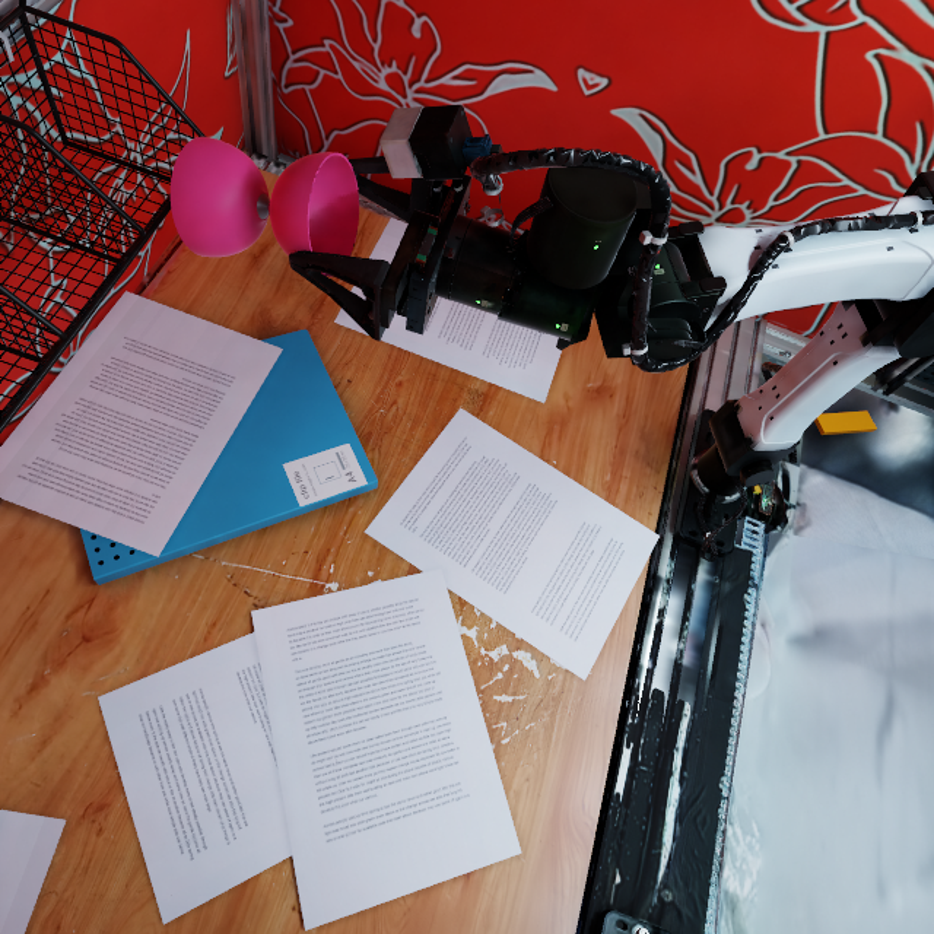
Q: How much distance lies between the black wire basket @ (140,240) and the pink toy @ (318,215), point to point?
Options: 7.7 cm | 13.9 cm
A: 13.9 cm
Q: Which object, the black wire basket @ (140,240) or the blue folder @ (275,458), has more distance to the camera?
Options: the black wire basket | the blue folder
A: the blue folder
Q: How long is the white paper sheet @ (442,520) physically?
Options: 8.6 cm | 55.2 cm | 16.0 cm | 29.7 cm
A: 29.7 cm
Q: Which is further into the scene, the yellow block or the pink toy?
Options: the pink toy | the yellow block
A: the yellow block
